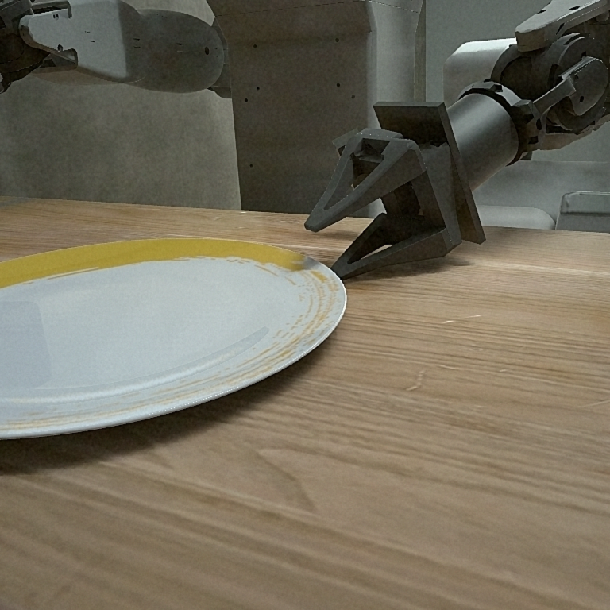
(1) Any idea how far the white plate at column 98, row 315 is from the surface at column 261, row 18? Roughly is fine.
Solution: Somewhere around 44 centimeters.
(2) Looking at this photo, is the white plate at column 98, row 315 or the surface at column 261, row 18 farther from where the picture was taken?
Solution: The surface at column 261, row 18.
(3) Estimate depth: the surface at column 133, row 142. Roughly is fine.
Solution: I'd say 122 centimeters.
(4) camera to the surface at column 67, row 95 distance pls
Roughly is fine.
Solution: It's about 107 centimeters away.
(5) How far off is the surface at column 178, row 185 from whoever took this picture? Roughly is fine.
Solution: Around 136 centimeters.
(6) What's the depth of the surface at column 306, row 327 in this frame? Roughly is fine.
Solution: 29 centimeters, roughly.
